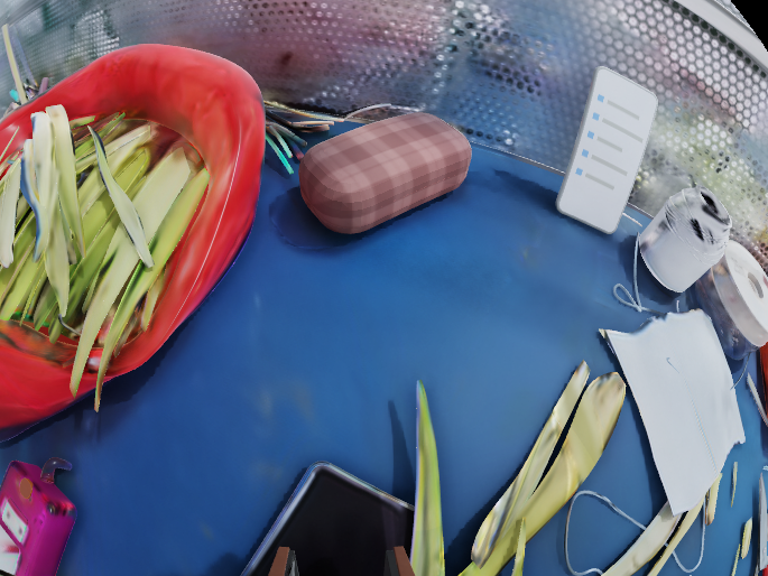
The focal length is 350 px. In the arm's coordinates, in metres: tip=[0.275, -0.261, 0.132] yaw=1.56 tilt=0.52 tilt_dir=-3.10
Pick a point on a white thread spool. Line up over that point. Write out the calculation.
White thread spool: at (678, 250)
Where the gripper would land: (342, 555)
Offset right in the picture: about 0.303 m
Offset up in the picture: about 0.189 m
Picture right, in the arm's axes = (cos(yaw), sin(yaw)) = (cos(1.56), sin(1.56)) = (0.011, 1.000)
Picture up, in the arm's axes = (-sin(yaw), cos(yaw)) = (-1.000, 0.011)
Move = offset right * picture right + offset up * picture up = 0.303 * (0.011, 1.000) + 0.189 * (-1.000, 0.011) = (-0.186, 0.305) m
New position = tip + move = (0.275, -0.261) + (-0.186, 0.305) = (0.089, 0.044) m
Length of the move = sqrt((-0.186)^2 + 0.305^2) = 0.357 m
Lined up already (within 0.02 m)? 0.357 >= 0.02, so no
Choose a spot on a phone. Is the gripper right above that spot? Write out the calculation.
Phone: at (604, 149)
Where the gripper would land: (342, 555)
Offset right in the picture: about 0.238 m
Offset up in the picture: about 0.279 m
Picture right, in the arm's axes = (cos(yaw), sin(yaw)) = (cos(1.56), sin(1.56)) = (0.011, 1.000)
Picture up, in the arm's axes = (-sin(yaw), cos(yaw)) = (-1.000, 0.011)
Move = offset right * picture right + offset up * picture up = 0.238 * (0.011, 1.000) + 0.279 * (-1.000, 0.011) = (-0.276, 0.241) m
New position = tip + move = (0.275, -0.261) + (-0.276, 0.241) = (-0.001, -0.020) m
Length of the move = sqrt((-0.276)^2 + 0.241^2) = 0.366 m
Lined up (within 0.02 m)? 0.366 >= 0.02, so no
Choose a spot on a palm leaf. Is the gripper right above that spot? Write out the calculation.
Palm leaf: at (112, 276)
Where the gripper would land: (342, 555)
Offset right in the picture: about -0.144 m
Offset up in the picture: about 0.149 m
Picture right, in the arm's axes = (cos(yaw), sin(yaw)) = (cos(1.56), sin(1.56)) = (0.011, 1.000)
Picture up, in the arm's axes = (-sin(yaw), cos(yaw)) = (-1.000, 0.011)
Move = offset right * picture right + offset up * picture up = -0.144 * (0.011, 1.000) + 0.149 * (-1.000, 0.011) = (-0.151, -0.142) m
New position = tip + move = (0.275, -0.261) + (-0.151, -0.142) = (0.124, -0.403) m
Length of the move = sqrt((-0.151)^2 + (-0.142)^2) = 0.207 m
Lined up (within 0.02 m)? 0.207 >= 0.02, so no
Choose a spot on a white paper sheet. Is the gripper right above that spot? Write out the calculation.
White paper sheet: at (705, 421)
Where the gripper would land: (342, 555)
Offset right in the picture: about 0.311 m
Offset up in the picture: about 0.042 m
Picture right, in the arm's axes = (cos(yaw), sin(yaw)) = (cos(1.56), sin(1.56)) = (0.011, 1.000)
Picture up, in the arm's axes = (-sin(yaw), cos(yaw)) = (-1.000, 0.011)
Move = offset right * picture right + offset up * picture up = 0.311 * (0.011, 1.000) + 0.042 * (-1.000, 0.011) = (-0.039, 0.311) m
New position = tip + move = (0.275, -0.261) + (-0.039, 0.311) = (0.236, 0.050) m
Length of the move = sqrt((-0.039)^2 + 0.311^2) = 0.313 m
Lined up (within 0.02 m)? 0.313 >= 0.02, so no
